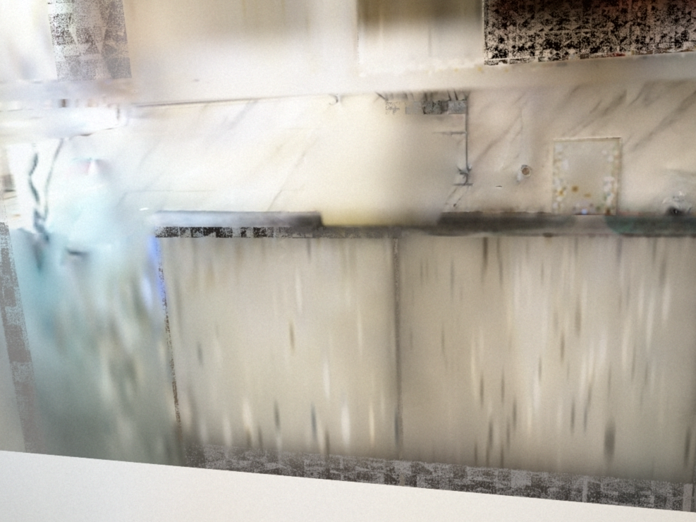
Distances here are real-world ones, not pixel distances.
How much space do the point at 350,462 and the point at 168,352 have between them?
814mm

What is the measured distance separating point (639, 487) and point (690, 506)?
176 millimetres

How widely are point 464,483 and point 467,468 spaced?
0.217ft

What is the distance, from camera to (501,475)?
245.3 cm

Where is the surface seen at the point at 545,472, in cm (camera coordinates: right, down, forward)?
(69.7, 74.8, 241.2)

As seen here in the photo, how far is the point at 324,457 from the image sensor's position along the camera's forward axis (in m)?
2.602

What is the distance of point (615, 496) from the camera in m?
2.375

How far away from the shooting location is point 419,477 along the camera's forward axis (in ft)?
8.305

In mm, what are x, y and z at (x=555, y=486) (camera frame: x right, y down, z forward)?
(734, 797, 2416)

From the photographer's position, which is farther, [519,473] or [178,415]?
[178,415]

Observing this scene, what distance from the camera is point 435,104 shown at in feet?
7.139

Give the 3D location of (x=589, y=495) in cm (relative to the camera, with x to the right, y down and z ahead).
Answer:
(84.6, 82.3, 239.6)

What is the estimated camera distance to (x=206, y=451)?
2718 millimetres

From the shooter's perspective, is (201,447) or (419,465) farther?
(201,447)

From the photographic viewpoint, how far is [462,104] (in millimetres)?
2157

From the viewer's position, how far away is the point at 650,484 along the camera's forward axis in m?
2.335

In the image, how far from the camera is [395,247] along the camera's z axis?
2327 millimetres

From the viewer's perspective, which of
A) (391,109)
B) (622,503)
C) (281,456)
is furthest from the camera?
(281,456)

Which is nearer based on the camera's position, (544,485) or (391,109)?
(391,109)

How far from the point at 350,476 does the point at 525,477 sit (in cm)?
64.5

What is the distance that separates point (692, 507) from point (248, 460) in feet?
5.262

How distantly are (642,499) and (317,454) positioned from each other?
3.816 ft

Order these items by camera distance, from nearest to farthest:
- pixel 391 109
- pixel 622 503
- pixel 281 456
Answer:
pixel 391 109 → pixel 622 503 → pixel 281 456
